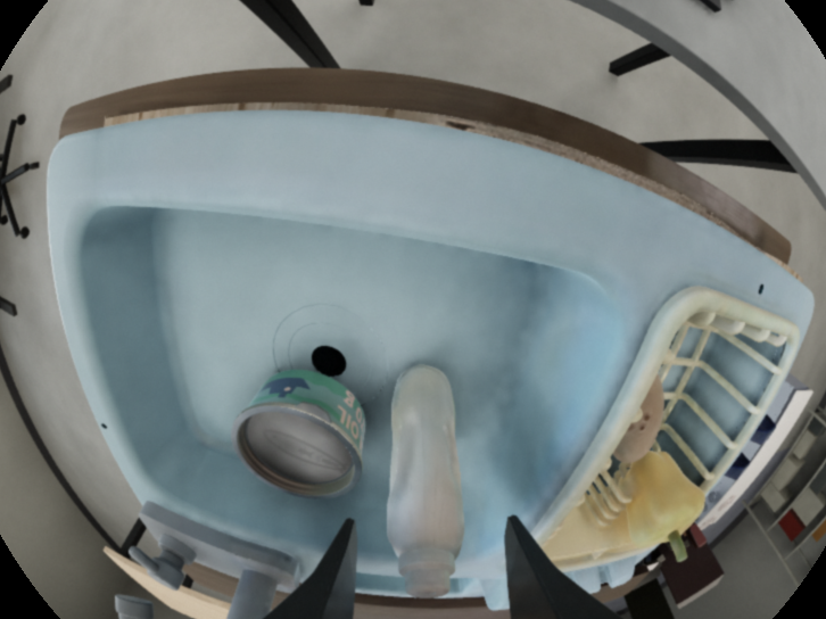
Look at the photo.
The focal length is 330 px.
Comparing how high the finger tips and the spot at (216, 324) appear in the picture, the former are lower.
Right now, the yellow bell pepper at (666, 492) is 13.7 centimeters from the gripper tips.
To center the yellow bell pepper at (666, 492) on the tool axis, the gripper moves 13.1 centimeters to the right and 2.7 centimeters down.
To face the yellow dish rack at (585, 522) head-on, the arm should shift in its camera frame down.
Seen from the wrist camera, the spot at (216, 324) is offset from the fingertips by 10.8 centimeters to the left.
